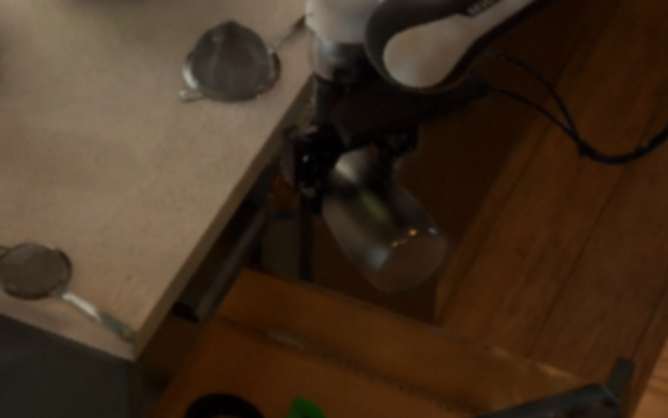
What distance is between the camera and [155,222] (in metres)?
2.907

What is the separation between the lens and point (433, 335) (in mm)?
3111

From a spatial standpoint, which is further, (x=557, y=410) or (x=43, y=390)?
(x=43, y=390)

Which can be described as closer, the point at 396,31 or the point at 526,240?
the point at 396,31

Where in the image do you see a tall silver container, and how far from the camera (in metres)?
(382,210), 2.765 metres

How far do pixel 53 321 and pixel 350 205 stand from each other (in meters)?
0.319

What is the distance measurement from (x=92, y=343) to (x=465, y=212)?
1.252 metres

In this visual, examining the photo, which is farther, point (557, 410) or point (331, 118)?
point (331, 118)

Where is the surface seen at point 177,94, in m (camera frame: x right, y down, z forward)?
(-0.166, -0.122, 3.039)

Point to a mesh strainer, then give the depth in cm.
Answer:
[242,72], 302.3 cm

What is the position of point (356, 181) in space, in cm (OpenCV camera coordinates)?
(2.2, -2.7, 279.6)

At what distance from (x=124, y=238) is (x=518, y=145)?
150.3 cm

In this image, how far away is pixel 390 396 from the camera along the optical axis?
3.165 metres

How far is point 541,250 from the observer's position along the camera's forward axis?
415.5cm

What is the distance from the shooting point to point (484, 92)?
2.721 meters

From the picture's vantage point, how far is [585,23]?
4.501 meters

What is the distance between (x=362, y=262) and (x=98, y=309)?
26.7cm

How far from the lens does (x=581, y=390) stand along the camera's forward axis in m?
2.199

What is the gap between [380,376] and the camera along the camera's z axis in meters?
3.186
